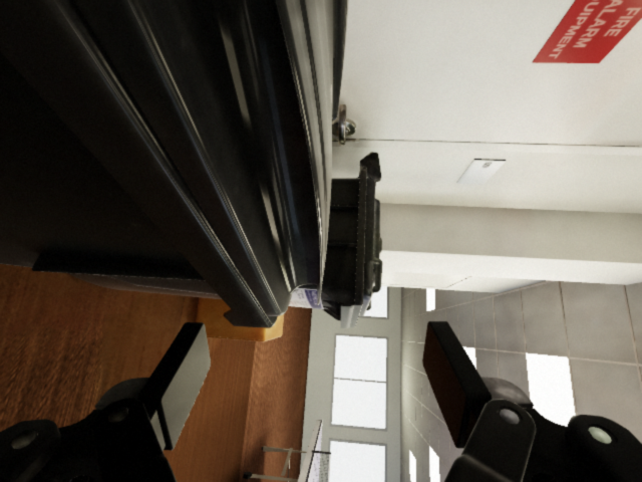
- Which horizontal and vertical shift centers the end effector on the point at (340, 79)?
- Right by 3.1 cm, up by 13.0 cm
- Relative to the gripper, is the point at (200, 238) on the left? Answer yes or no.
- Yes
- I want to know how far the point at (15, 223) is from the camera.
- 24.2 cm
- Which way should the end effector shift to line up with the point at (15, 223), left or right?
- Left
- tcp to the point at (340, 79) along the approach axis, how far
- 41.7 cm
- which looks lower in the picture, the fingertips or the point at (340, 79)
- The fingertips
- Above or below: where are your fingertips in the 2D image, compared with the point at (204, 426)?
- Above
